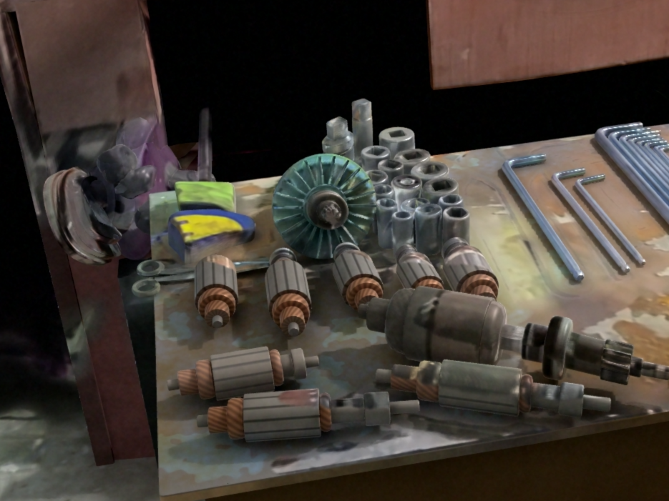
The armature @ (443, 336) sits 0.64 meters from the camera.
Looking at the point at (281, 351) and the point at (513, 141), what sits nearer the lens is the point at (281, 351).
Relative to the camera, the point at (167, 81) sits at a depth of 1.59 meters.
